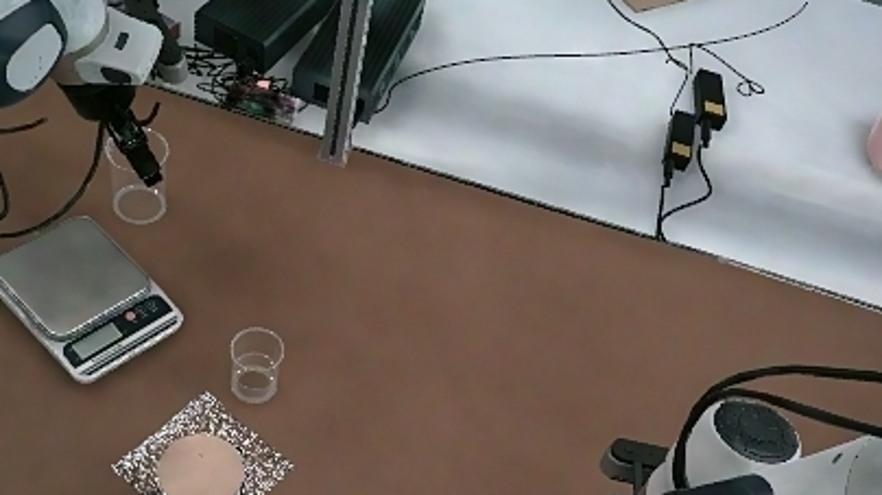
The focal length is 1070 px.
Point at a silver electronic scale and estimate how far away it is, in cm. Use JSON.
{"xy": [92, 310], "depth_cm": 120.9}
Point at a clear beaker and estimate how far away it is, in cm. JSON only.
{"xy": [267, 352], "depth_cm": 121.6}
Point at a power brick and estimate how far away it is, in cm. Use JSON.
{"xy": [677, 134], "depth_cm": 156.5}
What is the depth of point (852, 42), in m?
1.81
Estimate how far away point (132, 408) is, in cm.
119.1
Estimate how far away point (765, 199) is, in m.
1.55
